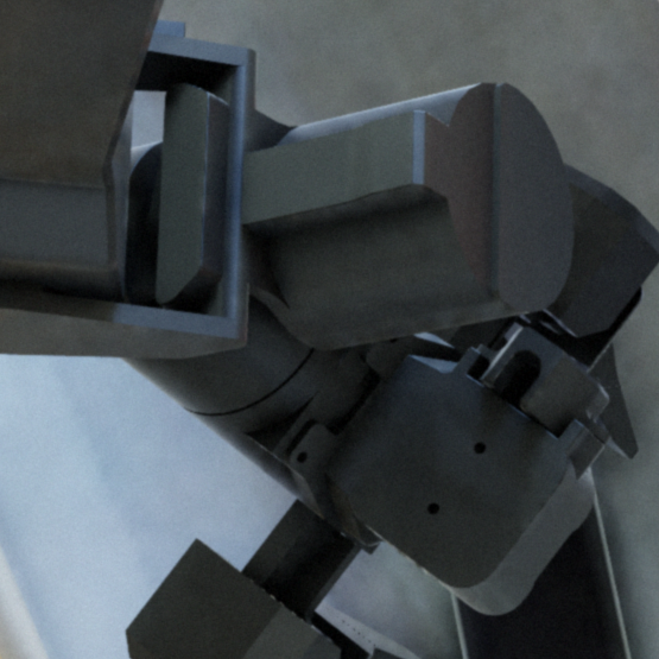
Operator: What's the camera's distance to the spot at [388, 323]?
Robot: ~29.0 inches
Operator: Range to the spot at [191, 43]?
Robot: ~29.2 inches
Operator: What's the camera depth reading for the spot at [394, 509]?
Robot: ~31.1 inches
